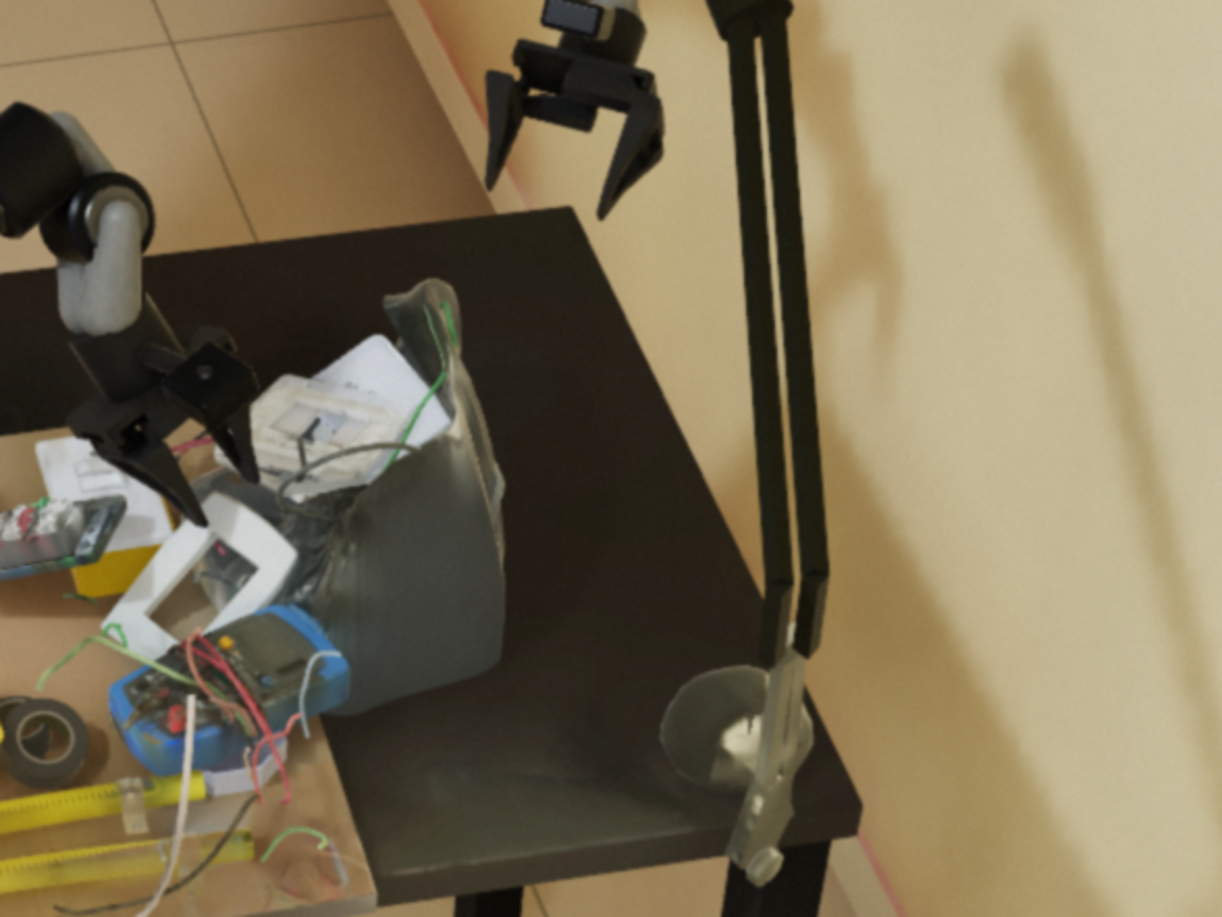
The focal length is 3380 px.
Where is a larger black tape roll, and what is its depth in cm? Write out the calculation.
Location: (23, 762)
Opposite edges: (29, 785), (57, 700)
Size in the image = sqrt((57 - 29)^2 + (785 - 700)^2) = 89 px
Actual size ≈ 5.6 cm
Distance = focal length * actual size / size in the image = 3380 * 5.6 / 89 = 212.7 cm
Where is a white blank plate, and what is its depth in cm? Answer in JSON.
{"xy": [387, 364], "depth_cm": 226.4}
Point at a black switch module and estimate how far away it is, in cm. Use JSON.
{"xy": [42, 535], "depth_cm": 210.5}
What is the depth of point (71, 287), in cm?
206.5
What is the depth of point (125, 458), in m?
2.082
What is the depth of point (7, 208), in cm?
199.8
